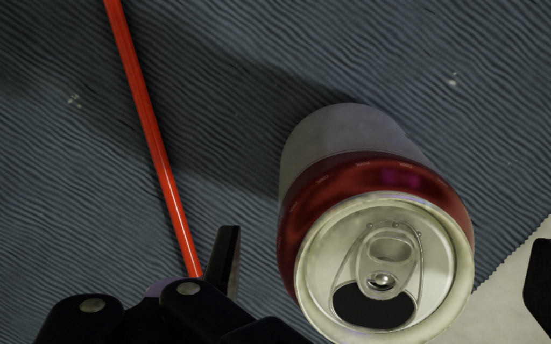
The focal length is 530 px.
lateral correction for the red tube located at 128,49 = Left.
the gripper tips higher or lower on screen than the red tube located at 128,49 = Lower.
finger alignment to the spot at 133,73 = 10.1 centimetres to the left, 4.0 centimetres up.
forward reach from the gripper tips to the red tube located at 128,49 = 9.5 centimetres.
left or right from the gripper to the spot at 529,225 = Right.
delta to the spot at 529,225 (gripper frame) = 9.8 centimetres to the right, 3.9 centimetres down, 10.3 centimetres forward.
